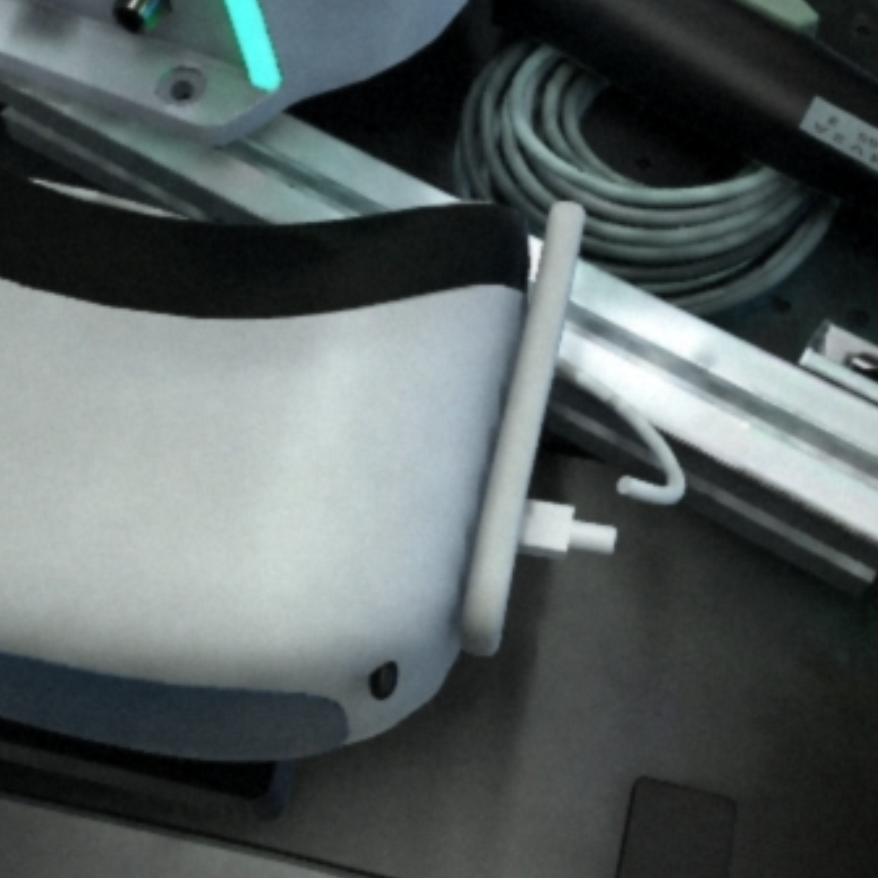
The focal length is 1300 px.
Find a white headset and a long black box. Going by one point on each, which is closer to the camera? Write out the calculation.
White headset: pixel (249, 578), depth ≈ 25.2 cm
Long black box: pixel (685, 48), depth ≈ 43.1 cm
Comparison: 25.2 < 43.1
Closer to the camera: white headset
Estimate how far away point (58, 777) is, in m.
0.370
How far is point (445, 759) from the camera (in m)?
0.368
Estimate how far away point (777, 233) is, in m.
0.432
